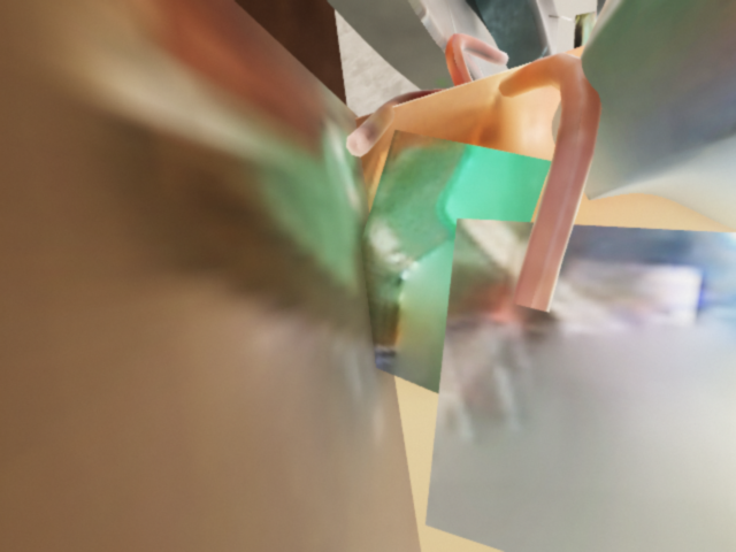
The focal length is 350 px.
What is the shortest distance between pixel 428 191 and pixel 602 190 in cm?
9.4

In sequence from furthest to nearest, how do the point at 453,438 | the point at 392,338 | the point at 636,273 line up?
the point at 392,338, the point at 453,438, the point at 636,273

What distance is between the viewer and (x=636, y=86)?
0.386ft

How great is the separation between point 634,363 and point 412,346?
118 millimetres

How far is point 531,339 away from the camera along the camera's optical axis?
0.15 m

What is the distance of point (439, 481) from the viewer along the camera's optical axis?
167mm

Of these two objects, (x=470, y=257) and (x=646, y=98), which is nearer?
(x=646, y=98)

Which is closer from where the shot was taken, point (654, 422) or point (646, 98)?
point (646, 98)

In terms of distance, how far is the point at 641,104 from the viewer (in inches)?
4.73

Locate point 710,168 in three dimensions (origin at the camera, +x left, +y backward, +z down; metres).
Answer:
(-0.137, -0.142, -0.043)

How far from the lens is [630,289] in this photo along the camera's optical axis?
13.9 centimetres

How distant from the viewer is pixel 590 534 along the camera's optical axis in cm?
14.7

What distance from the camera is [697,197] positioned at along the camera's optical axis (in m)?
0.18

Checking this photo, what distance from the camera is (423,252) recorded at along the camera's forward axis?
0.23m

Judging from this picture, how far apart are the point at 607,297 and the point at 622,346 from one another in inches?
0.80

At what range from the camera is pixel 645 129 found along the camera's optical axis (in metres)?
0.12

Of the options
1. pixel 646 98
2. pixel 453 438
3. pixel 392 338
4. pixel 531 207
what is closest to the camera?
pixel 646 98

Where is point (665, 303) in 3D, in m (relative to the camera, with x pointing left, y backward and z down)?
(-0.113, -0.135, 0.010)

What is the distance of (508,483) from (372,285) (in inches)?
5.17

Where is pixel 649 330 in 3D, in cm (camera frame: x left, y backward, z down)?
(-10.9, -13.7, 2.1)

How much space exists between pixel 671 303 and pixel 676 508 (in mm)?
80

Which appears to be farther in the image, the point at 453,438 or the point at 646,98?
the point at 453,438
